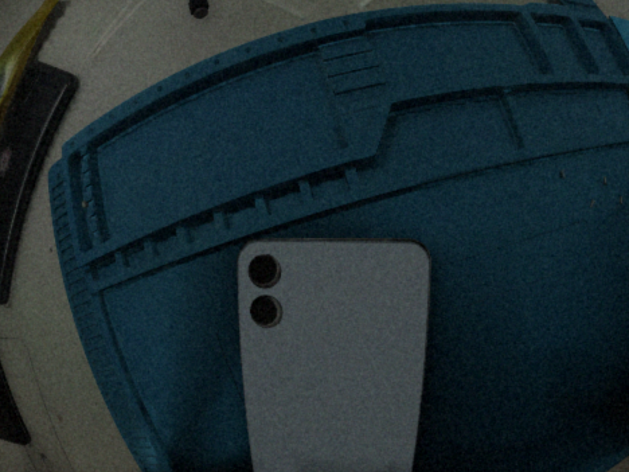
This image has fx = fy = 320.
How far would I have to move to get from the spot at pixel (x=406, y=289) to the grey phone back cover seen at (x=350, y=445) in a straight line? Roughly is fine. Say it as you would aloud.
Seven centimetres.
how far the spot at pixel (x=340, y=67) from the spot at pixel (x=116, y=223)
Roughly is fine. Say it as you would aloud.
Thirteen centimetres.
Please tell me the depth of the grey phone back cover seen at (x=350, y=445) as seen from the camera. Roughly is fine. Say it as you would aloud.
Eleven centimetres.
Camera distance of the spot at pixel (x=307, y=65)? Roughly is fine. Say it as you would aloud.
Thirteen centimetres.
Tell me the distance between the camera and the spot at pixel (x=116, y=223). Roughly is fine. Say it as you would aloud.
Fourteen centimetres.
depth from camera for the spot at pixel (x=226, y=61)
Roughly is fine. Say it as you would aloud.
Thirteen centimetres.
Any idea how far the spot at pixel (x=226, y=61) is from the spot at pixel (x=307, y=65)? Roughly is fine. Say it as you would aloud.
Four centimetres.
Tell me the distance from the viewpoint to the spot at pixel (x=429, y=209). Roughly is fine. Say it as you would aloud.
Thirteen centimetres.
